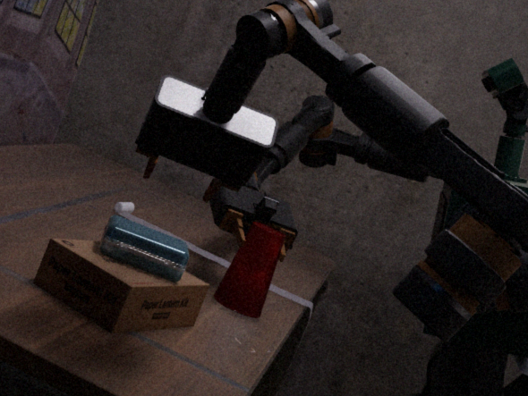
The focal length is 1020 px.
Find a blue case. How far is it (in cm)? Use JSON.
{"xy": [125, 249], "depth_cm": 133.8}
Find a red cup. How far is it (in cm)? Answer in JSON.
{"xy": [245, 278], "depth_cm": 158.7}
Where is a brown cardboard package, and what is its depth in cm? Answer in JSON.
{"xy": [131, 307], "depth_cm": 127.0}
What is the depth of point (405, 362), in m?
2.44
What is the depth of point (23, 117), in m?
2.25
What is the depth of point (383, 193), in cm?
246.4
